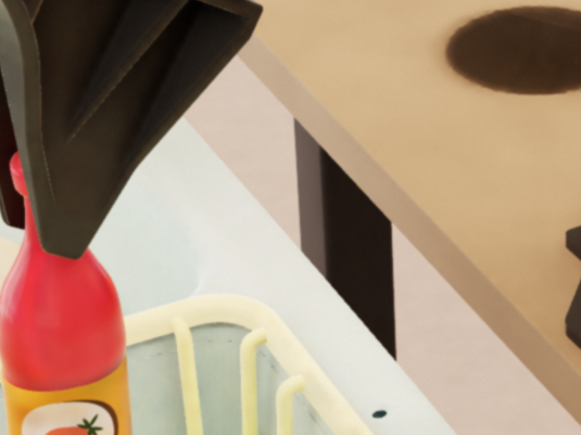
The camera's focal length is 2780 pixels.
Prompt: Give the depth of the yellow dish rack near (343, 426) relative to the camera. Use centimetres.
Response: 73

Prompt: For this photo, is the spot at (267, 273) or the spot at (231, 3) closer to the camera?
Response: spot at (231, 3)

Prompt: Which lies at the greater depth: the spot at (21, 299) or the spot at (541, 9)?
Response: spot at (541, 9)

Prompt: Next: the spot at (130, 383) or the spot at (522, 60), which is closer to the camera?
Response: spot at (130, 383)

